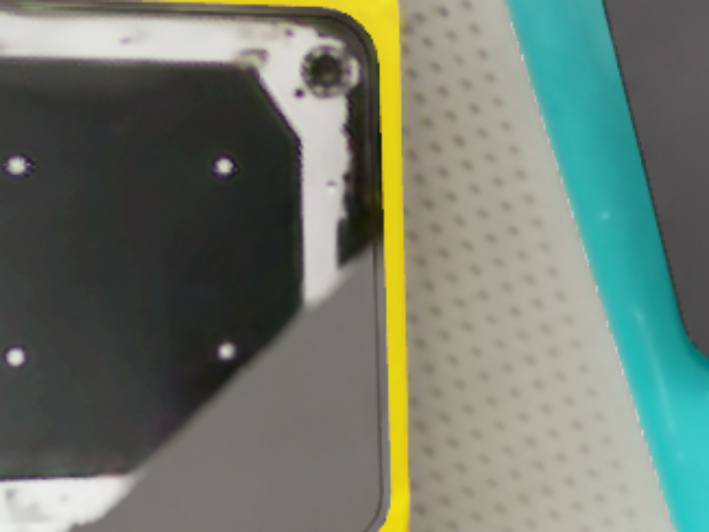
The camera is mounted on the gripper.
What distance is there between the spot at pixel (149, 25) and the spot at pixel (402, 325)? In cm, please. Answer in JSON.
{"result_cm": 5.6}
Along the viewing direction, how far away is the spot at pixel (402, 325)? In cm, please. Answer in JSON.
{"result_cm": 23.6}
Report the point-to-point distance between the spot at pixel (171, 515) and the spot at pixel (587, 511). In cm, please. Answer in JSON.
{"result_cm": 6.5}
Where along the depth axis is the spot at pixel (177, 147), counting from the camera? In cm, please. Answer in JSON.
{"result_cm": 22.5}
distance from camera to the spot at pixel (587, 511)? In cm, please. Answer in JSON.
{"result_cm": 24.4}
